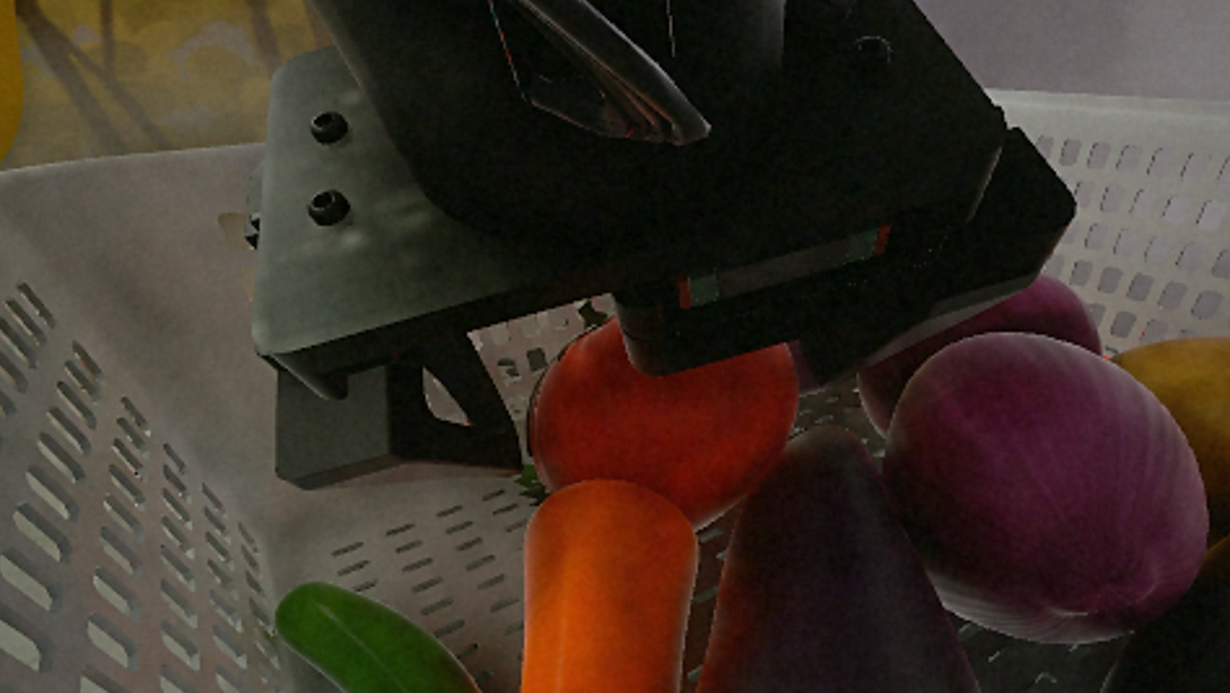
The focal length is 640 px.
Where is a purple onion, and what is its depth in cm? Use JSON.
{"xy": [1078, 510], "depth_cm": 12.1}
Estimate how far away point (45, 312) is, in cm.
12.6
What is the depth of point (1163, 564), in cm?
11.9
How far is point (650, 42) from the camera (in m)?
0.059
